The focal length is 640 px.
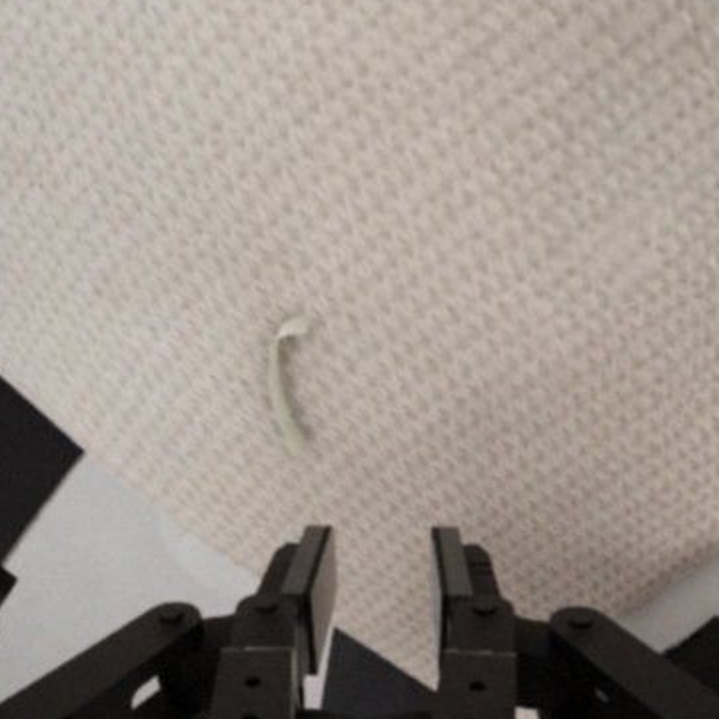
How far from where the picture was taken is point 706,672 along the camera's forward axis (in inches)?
9.70

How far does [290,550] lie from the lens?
0.154 m

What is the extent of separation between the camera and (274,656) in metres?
0.095

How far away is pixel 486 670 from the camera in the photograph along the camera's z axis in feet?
0.295

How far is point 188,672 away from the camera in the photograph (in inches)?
4.38

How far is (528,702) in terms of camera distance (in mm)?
109

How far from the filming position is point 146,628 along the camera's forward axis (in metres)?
0.110

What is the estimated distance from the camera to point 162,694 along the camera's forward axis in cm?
11.4
